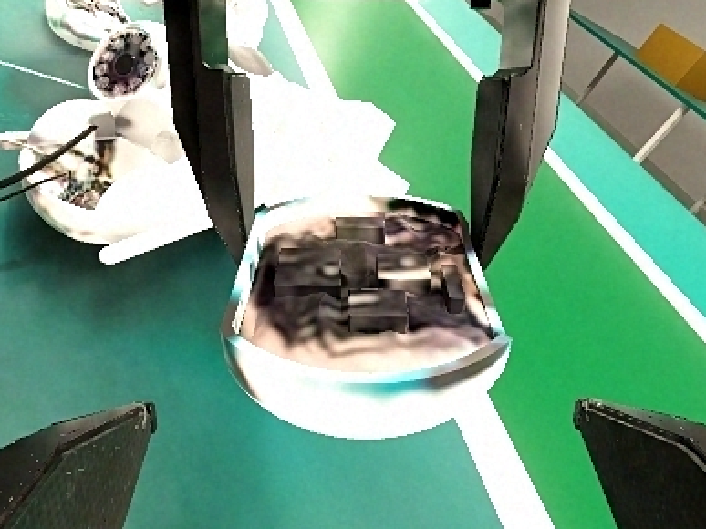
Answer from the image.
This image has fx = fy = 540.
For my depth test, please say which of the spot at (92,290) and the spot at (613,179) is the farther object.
the spot at (613,179)
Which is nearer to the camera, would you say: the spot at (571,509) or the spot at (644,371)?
the spot at (571,509)
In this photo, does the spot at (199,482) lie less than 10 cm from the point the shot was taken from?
no
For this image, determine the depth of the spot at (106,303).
~29.1 cm
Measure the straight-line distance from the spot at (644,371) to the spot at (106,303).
~47.4 cm
